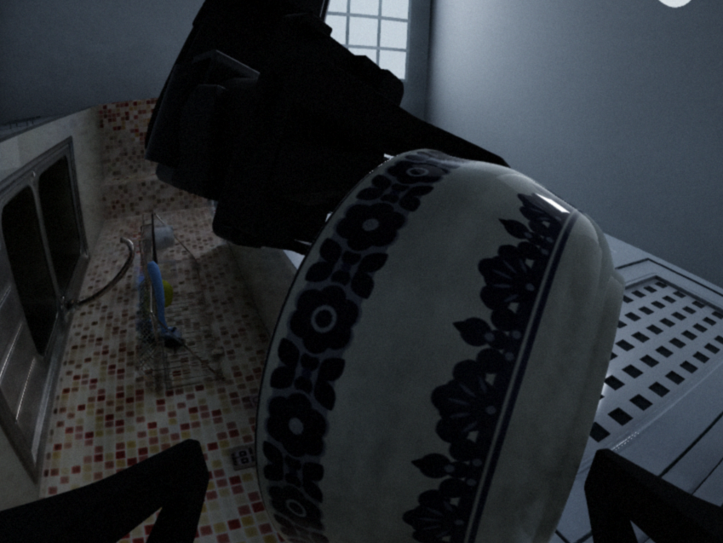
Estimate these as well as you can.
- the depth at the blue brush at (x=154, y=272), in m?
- 0.999m
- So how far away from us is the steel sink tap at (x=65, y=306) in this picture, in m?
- 1.106m
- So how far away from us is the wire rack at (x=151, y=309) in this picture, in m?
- 0.887m
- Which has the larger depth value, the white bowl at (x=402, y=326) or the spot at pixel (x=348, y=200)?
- the spot at pixel (x=348, y=200)
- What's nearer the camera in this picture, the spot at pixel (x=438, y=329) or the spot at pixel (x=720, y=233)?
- the spot at pixel (x=438, y=329)
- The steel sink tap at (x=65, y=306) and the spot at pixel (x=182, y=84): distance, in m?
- 1.198m
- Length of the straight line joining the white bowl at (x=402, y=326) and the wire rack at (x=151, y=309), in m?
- 0.927m
